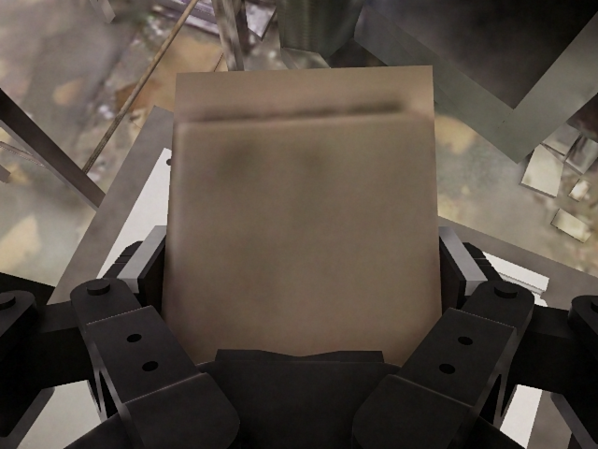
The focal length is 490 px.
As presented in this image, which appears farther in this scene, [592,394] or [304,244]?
[304,244]

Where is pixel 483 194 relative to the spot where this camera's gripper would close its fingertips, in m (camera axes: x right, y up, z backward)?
(0.333, 0.064, -0.738)

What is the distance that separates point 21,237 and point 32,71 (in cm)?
33.3

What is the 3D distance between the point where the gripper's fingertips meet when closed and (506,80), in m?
0.785

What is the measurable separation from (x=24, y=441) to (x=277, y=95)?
0.224 metres

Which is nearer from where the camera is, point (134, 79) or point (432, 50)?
point (432, 50)

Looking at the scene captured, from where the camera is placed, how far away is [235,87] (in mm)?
146

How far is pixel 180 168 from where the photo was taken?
0.461ft

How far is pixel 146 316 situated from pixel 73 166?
1.885 ft

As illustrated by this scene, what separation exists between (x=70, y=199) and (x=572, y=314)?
928mm

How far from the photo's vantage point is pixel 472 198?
893mm

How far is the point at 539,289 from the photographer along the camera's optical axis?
26.5 cm

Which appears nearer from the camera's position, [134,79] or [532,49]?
[532,49]

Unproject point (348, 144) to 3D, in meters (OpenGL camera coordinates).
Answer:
(0.014, 0.023, -0.142)

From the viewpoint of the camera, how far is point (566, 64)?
658 mm

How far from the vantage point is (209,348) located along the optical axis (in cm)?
13.0

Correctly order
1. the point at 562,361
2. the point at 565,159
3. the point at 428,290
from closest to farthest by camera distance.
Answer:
the point at 562,361 < the point at 428,290 < the point at 565,159

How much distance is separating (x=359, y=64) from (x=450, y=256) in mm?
899

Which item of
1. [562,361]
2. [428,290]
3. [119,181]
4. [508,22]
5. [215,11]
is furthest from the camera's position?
[508,22]

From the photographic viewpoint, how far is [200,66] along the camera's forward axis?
96.2 centimetres

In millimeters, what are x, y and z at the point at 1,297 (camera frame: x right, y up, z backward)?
(-63, -15, -104)

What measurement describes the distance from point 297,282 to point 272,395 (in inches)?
2.15

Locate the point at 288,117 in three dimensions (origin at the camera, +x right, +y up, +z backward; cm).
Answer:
(-0.3, 3.1, -14.4)

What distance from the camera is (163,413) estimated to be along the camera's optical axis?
0.065m

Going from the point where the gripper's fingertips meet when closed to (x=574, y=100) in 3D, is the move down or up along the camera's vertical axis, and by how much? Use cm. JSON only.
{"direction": "up", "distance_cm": 18.3}

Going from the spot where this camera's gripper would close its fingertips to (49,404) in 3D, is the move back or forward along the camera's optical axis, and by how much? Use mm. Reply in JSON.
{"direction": "forward", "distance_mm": 97}

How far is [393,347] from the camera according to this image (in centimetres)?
13.0
